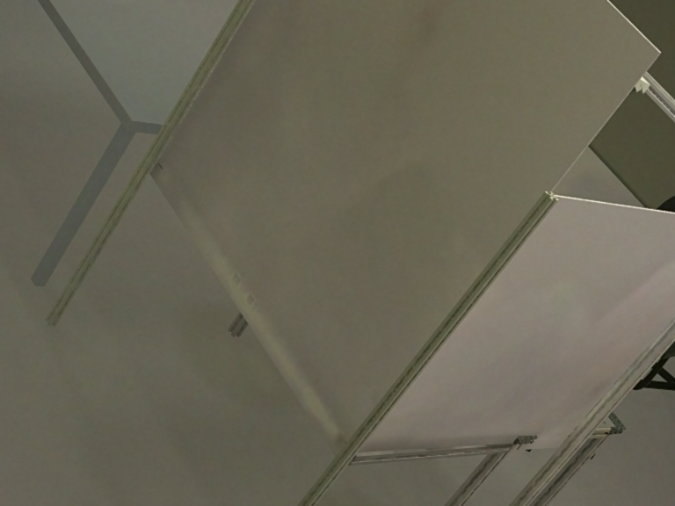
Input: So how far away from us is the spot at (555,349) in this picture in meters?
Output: ~4.22 meters.
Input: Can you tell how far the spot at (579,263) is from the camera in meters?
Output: ~3.91 meters.
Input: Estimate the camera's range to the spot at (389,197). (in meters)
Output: ~3.94 meters.
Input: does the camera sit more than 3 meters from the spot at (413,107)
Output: Yes.
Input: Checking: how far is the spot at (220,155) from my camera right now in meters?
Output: ~4.44 meters.
